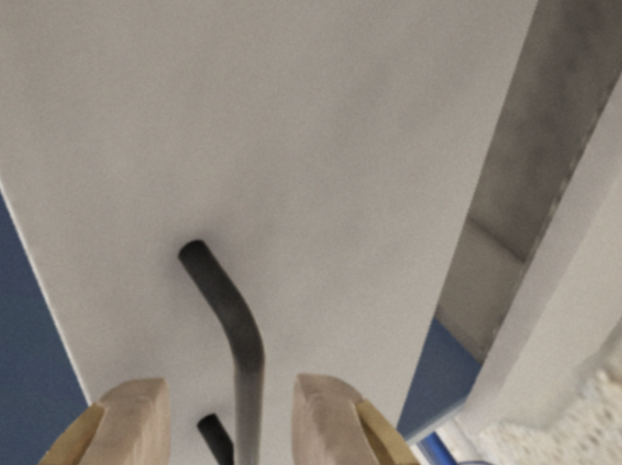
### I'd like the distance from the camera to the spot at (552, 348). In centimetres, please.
About 45.3 cm.

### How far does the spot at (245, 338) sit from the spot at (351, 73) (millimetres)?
roughly 64 mm

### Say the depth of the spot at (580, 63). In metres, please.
That's 0.423 m.

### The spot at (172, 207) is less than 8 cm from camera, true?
Nope

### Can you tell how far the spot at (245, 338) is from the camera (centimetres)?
Roughly 14.0 cm.

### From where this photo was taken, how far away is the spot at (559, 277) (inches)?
14.0 in, roughly.

